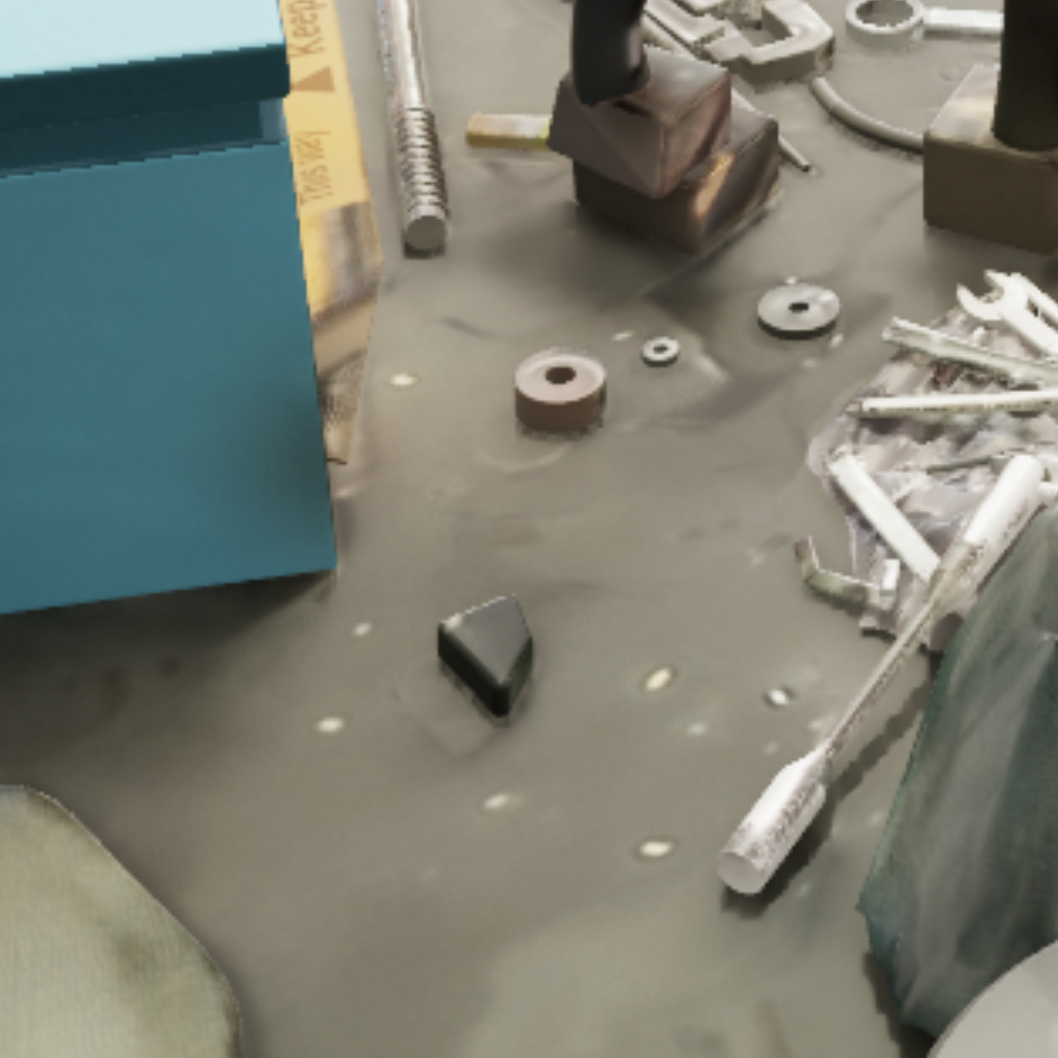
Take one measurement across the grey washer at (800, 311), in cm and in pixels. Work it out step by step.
True size ≈ 4.9 cm
Opposite edges: (758, 311), (841, 311)
Size in the image = 841 - 758 = 83 px
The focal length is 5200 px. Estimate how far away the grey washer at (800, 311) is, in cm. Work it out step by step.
Distance from the camera = focal length * true size / size in the image = 5200 * 4.9 / 83 = 307.0 cm
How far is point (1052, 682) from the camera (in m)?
2.687
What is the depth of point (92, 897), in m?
2.646
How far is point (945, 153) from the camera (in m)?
3.122
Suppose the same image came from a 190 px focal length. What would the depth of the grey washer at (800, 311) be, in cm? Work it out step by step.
Distance from the camera = focal length * true size / size in the image = 190 * 4.9 / 83 = 11.2 cm
